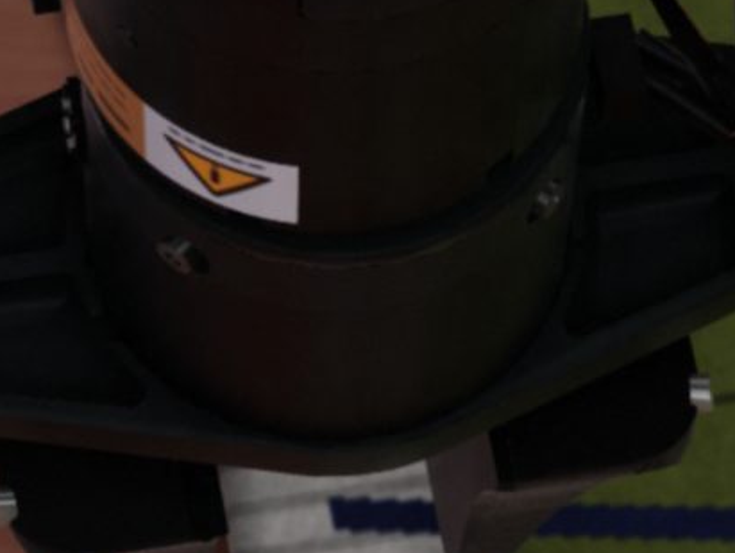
Out of point x=372, y=126 and point x=381, y=525, which is closer in? -> point x=372, y=126
Depth of point x=24, y=484 from the viewer? -> 70 centimeters
How far does point x=56, y=221 lie from the point of view of this shot? -> 69 centimeters
How much is the distance from point x=24, y=484 to point x=372, y=126? -> 11 centimeters
Camera-to-point x=335, y=169 range? -> 62 centimeters
